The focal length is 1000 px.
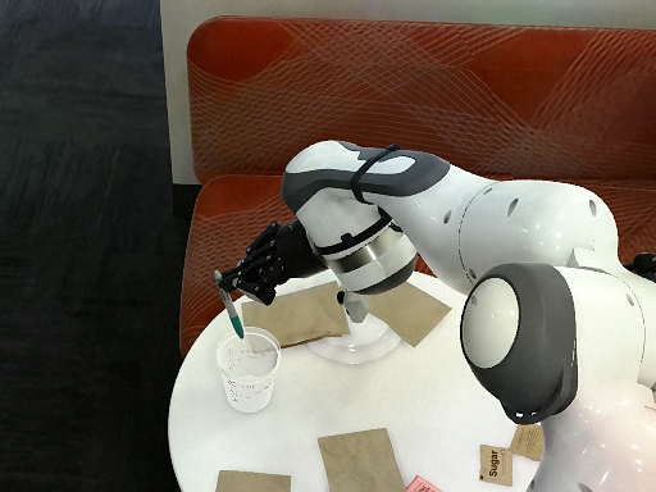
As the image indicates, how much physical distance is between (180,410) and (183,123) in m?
1.163

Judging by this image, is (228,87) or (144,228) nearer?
(228,87)

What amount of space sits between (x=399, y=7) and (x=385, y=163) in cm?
136.9

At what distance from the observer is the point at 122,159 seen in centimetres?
291.2

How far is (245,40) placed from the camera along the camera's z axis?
6.770 ft

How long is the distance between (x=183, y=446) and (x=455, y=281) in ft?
2.312

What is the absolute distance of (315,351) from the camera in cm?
159.7

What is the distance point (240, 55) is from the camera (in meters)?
2.070

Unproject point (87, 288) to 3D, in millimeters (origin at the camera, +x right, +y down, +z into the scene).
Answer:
(-618, 110, 2579)

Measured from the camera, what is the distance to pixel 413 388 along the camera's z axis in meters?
1.563

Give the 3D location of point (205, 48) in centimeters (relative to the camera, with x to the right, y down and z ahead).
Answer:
(-25.3, -40.9, 207.1)

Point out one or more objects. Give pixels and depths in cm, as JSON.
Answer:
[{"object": "clear cup", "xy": [241, 373], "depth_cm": 155.3}, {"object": "clear plastic disc", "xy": [356, 346], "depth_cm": 159.9}, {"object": "brown sugar packet", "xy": [490, 459], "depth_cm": 148.2}]

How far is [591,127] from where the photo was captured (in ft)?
7.269

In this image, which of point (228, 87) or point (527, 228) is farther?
point (228, 87)

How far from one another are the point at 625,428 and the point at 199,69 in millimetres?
1561

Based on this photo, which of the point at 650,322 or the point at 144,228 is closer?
the point at 650,322

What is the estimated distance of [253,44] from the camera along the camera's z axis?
81.29 inches

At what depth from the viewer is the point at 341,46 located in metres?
2.073
